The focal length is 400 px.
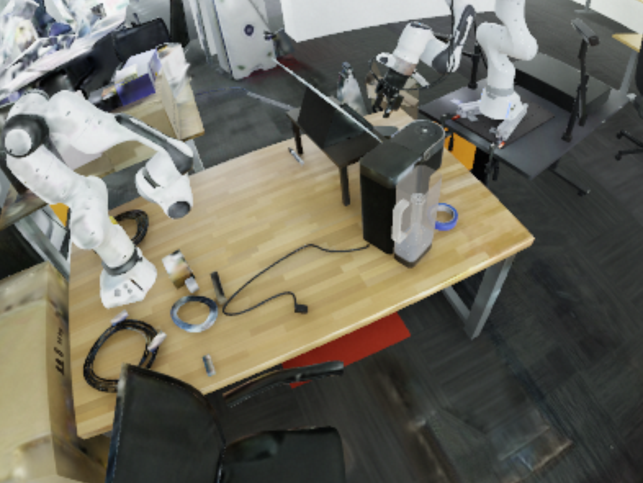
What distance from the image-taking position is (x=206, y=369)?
100.7 centimetres

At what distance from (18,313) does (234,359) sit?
32.66 inches

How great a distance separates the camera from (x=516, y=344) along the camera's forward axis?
168.6 cm

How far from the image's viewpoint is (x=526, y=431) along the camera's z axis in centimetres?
141.5

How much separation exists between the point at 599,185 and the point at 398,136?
2.124 meters

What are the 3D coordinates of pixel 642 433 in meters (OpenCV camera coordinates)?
(1.493, 0.891, 1.264)

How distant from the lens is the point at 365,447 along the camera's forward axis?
4.883 feet

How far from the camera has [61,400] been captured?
0.970 m

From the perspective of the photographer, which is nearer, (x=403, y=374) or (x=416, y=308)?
(x=403, y=374)

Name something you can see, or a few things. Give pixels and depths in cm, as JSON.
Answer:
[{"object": "water tank", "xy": [406, 220], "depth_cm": 101.5}, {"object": "dark stand", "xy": [365, 144], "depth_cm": 124.8}, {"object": "cable coil", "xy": [211, 308], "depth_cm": 112.8}, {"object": "coffee machine", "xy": [388, 167], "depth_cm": 99.1}, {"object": "coiled black cable", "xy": [156, 344], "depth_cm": 106.0}, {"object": "whiteboard", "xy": [314, 113], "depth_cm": 126.8}]

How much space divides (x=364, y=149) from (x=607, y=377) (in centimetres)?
158.2

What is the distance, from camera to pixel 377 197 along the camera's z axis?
1.052m

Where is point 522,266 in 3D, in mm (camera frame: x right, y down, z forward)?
(1095, 129, 1965)

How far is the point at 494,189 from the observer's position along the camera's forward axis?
2.361m

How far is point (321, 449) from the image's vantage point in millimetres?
1085

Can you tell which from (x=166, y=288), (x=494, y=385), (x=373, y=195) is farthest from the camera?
(x=494, y=385)

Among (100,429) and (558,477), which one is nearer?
(100,429)

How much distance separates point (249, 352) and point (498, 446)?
1150 millimetres
